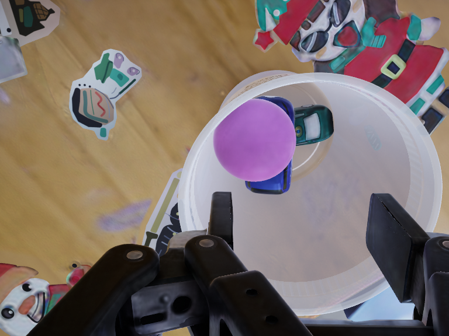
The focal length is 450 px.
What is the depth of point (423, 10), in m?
0.304
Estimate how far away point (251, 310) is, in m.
0.086
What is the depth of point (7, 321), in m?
0.384
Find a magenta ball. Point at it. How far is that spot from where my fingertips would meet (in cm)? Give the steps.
Where the fingertips would meet: at (297, 213), depth: about 16.9 cm
Magenta ball: at (260, 154), depth: about 24.5 cm
Forward = object depth - fingertip depth = 24.5 - 16.9 = 7.6 cm
Right of the fingertips: about -0.8 cm
Down from the fingertips: about -2.4 cm
Straight-line distance = sqrt(forward^2 + right^2 + down^2) = sqrt(7.6^2 + (-0.8)^2 + (-2.4)^2) = 8.0 cm
